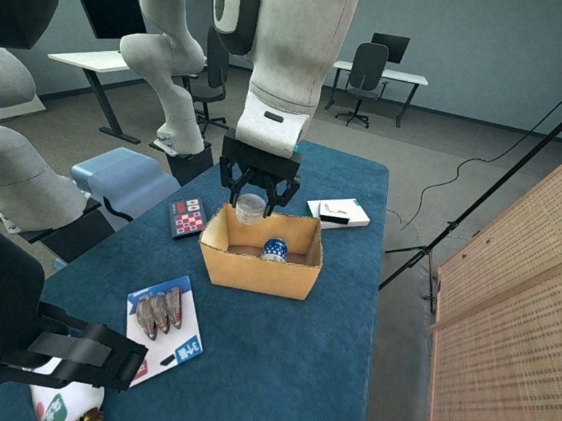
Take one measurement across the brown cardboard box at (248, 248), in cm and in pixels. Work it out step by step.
Actual size ≈ 24.8 cm
Edges: (198, 240), (322, 260)
Size in the image = sqrt((322 - 198)^2 + (260 - 240)^2) = 126 px
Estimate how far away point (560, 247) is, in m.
0.704
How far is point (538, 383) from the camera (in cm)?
56.3
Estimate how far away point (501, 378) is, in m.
0.661
